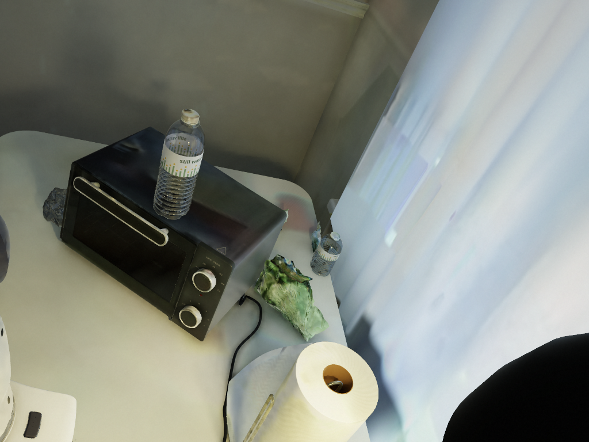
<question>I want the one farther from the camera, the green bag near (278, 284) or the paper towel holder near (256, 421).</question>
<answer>It would be the green bag.</answer>
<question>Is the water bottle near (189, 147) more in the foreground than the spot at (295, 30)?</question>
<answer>Yep.</answer>
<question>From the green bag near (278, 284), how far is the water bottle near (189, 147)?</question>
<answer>They're about 0.360 metres apart.</answer>
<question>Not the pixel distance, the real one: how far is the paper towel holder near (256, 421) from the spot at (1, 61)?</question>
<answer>~1.383 metres</answer>
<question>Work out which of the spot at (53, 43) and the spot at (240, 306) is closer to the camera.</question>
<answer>The nearer one is the spot at (240, 306).</answer>
